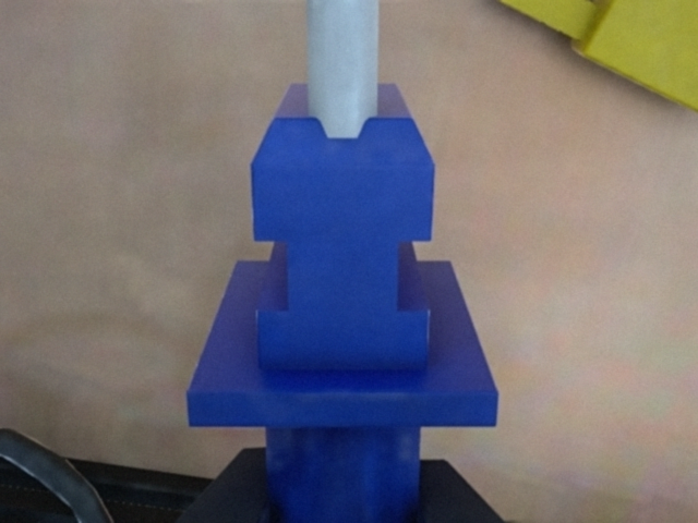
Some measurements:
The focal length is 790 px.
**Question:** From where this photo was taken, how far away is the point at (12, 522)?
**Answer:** I'd estimate 17.6cm.

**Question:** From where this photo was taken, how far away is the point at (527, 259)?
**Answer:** I'd estimate 17.2cm.

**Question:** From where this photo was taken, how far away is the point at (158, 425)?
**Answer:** I'd estimate 19.2cm.

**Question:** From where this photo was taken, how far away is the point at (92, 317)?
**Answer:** I'd estimate 18.1cm.

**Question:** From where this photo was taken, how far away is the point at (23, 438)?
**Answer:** I'd estimate 16.2cm.

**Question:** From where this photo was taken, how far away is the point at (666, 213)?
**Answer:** I'd estimate 16.7cm.

